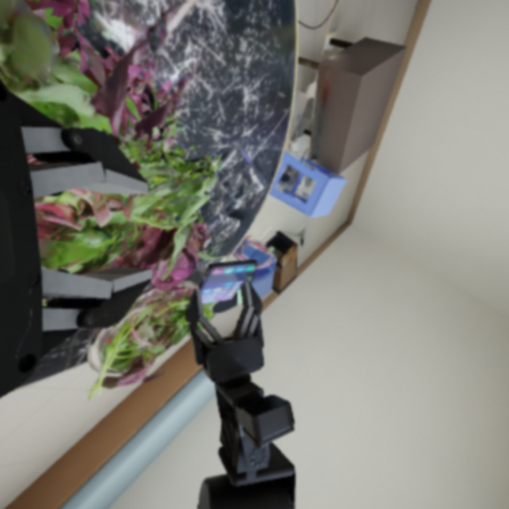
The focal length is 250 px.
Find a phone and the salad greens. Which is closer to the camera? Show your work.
Phone: at (232, 273), depth: about 33.2 cm
Salad greens: at (162, 326), depth: about 50.8 cm
Comparison: 33.2 < 50.8
Answer: phone
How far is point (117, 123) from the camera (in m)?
0.220
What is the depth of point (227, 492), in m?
0.319
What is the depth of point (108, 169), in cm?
11.6
